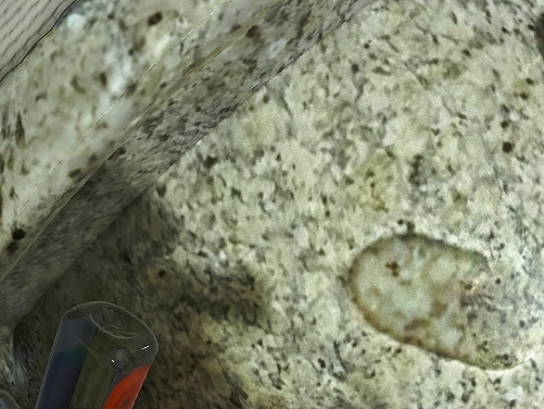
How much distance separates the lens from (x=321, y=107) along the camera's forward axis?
266 mm

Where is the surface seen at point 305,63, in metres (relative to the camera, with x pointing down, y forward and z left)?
(-0.095, 0.271, -0.022)

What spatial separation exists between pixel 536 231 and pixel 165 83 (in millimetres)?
229

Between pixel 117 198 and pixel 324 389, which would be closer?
pixel 324 389

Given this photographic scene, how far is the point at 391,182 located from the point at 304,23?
0.363 ft

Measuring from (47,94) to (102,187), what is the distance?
0.263 ft

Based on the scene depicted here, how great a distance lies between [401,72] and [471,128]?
0.189 feet

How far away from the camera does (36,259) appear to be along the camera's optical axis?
0.258m

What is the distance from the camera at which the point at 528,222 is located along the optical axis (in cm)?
22.8

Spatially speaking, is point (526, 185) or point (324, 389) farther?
point (324, 389)

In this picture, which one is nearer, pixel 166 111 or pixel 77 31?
pixel 77 31

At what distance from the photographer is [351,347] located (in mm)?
250

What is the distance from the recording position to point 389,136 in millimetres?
254

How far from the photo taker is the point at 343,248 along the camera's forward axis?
10.09 inches

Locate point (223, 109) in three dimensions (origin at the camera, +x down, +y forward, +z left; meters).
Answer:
(-0.062, 0.269, 0.032)

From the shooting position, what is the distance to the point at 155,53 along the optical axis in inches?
6.68

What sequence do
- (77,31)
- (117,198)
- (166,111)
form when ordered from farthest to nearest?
(117,198)
(166,111)
(77,31)

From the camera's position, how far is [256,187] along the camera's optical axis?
27.3 cm

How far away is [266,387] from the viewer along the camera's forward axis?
10.30 inches

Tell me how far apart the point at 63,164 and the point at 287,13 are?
14.2 centimetres

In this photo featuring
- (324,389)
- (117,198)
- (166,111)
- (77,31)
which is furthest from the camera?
(117,198)

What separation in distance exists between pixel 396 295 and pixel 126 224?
7.68 inches

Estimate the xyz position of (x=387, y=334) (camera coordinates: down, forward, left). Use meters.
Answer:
(0.080, 0.245, -0.072)
